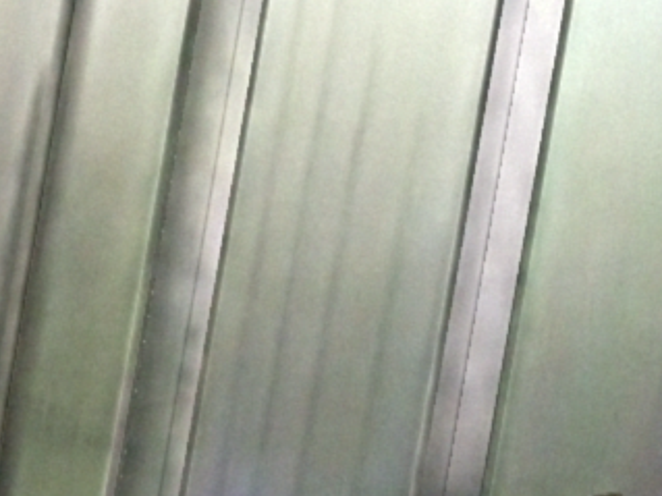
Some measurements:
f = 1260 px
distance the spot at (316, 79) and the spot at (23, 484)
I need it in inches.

Best guess: 2.6 in.

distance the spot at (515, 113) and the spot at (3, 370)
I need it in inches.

Best guess: 3.1 in.

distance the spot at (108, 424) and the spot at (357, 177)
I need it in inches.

Best guess: 1.8 in.

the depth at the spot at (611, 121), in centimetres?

It's about 16.4 cm away.

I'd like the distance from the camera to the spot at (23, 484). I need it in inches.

6.8 in from the camera.

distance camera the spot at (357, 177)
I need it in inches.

6.6 in or so.

